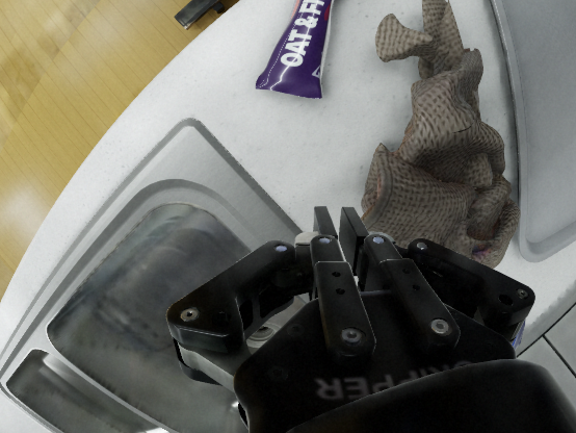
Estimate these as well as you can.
What's the front-to-back distance from the brown cloth at (442, 181) to the point at (68, 299), relative to the camera? Use centimeters. Roughly is fine. Don't use digits.
Answer:
nine centimetres
What's the depth to the purple snack bar at (300, 41)? Use centimeters. Roughly is fine. Don't use digits.
Answer:
eighteen centimetres
Determine whether the point at (551, 228) is positioned farther from the camera than the point at (336, 337). Reply YES or NO.
Answer:
YES
The point at (7, 335) and the point at (234, 0): which of them is farther from the lens?
Answer:
the point at (234, 0)
Is the point at (566, 119) nearer the camera than the point at (291, 46), or is it the reverse?
Answer:
the point at (291, 46)
